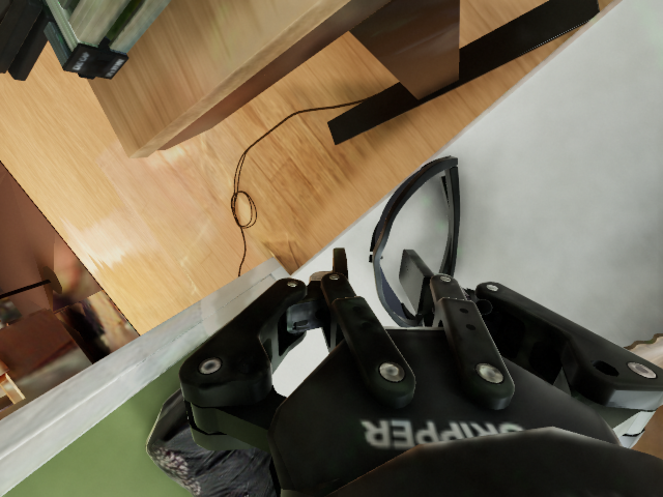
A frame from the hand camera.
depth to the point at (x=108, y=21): 0.21 m
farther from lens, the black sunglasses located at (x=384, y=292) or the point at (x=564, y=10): The point at (x=564, y=10)
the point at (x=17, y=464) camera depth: 0.51 m
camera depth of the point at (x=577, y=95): 0.15 m
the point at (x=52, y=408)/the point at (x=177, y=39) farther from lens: The point at (x=52, y=408)
